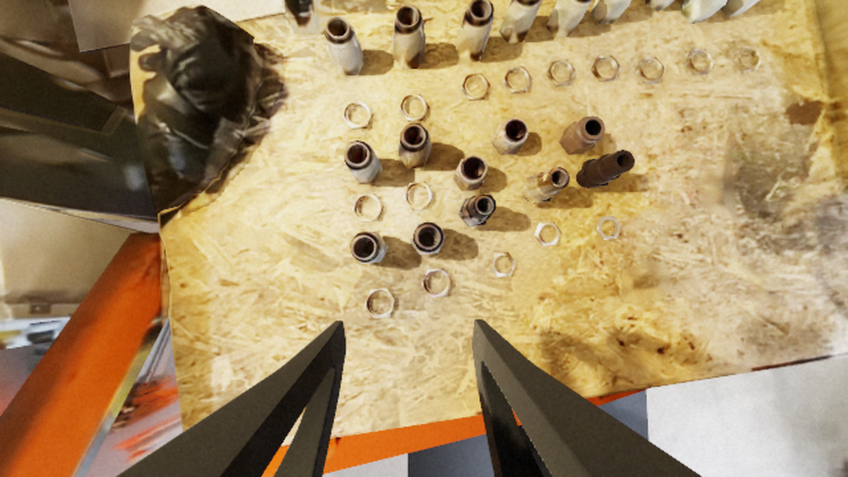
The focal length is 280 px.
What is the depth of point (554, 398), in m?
0.060
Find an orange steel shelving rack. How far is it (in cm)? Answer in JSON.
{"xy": [125, 321], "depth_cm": 21.8}
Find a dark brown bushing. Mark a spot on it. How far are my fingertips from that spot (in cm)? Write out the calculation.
Where the fingertips would meet: pixel (409, 333), depth ≈ 10.9 cm
Dark brown bushing: pixel (598, 174), depth ≈ 24.3 cm
Forward = object depth - fingertip depth = 24.3 - 10.9 = 13.4 cm
Right of the fingertips ≈ 15.5 cm
Down from the fingertips ≈ -9.1 cm
Total distance = sqrt(forward^2 + right^2 + down^2) = sqrt(13.4^2 + 15.5^2 + (-9.1)^2) = 22.4 cm
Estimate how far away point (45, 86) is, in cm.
26.2
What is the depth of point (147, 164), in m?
0.227
